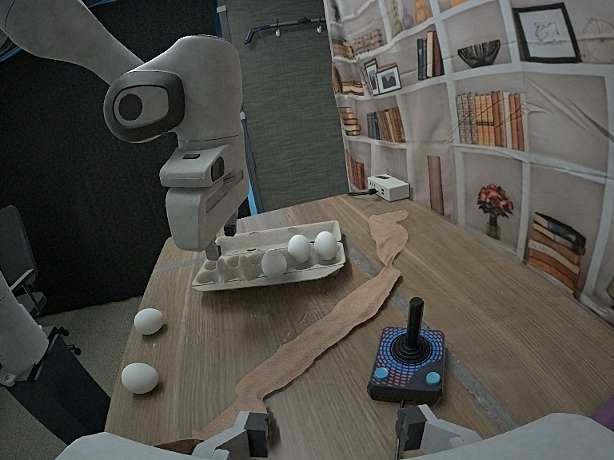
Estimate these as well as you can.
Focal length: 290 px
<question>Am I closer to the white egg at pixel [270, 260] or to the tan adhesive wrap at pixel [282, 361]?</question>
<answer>Between the tan adhesive wrap at pixel [282, 361] and the white egg at pixel [270, 260], the end-of-arm tool is nearest to the tan adhesive wrap.</answer>
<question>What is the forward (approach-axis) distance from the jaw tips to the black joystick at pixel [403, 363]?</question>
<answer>In the pointing direction, the distance still to close between the jaws and the black joystick at pixel [403, 363] is 6.6 inches.</answer>
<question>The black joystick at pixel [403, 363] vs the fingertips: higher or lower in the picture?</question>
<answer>The black joystick at pixel [403, 363] is higher in the picture.</answer>
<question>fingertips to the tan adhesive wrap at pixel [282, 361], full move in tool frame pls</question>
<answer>The TCP reaches the tan adhesive wrap at pixel [282, 361] after a tool-frame translation of 1.8 inches to the left, 2.8 inches down and 9.3 inches forward.</answer>
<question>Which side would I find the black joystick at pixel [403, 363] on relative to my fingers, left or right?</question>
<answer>To bring the tool in line with the black joystick at pixel [403, 363], nudge it right.</answer>
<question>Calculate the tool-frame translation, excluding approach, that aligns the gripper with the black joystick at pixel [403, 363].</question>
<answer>The sideways and vertical offset from the gripper's axis to the black joystick at pixel [403, 363] is 3.7 inches to the right and 1.9 inches down.</answer>
